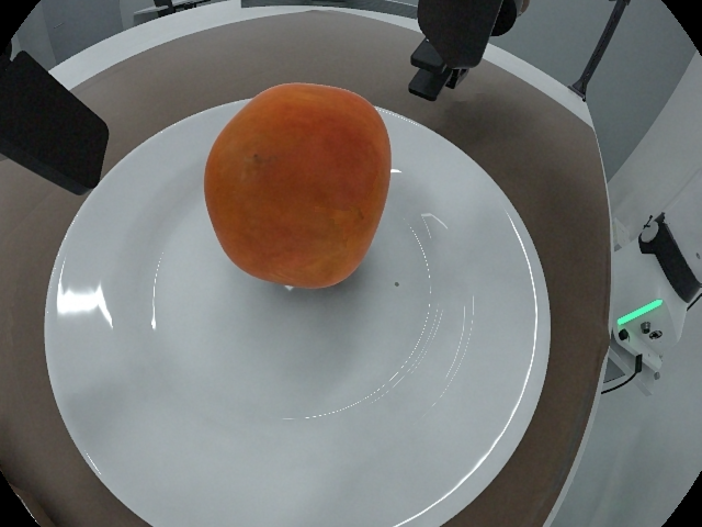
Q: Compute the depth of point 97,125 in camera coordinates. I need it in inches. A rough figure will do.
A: 2 inches
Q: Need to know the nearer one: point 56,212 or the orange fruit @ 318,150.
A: the orange fruit @ 318,150
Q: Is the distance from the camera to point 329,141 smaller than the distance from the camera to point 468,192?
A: yes
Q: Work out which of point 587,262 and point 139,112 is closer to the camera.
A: point 587,262
